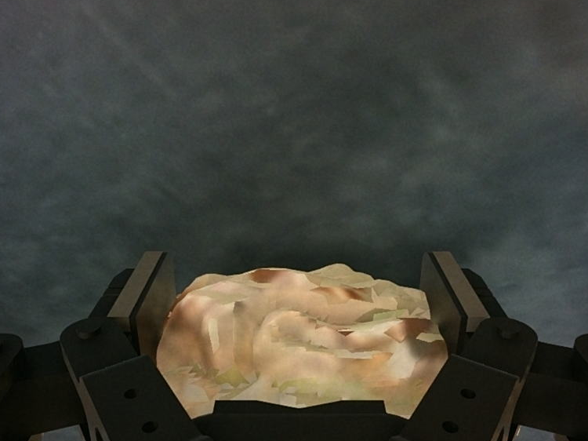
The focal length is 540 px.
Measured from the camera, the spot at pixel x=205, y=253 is 18.6 centimeters away.
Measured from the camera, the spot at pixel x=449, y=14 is 13.3 centimeters away.
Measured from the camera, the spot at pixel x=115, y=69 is 14.2 centimeters away.
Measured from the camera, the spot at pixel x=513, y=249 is 18.6 centimeters away.
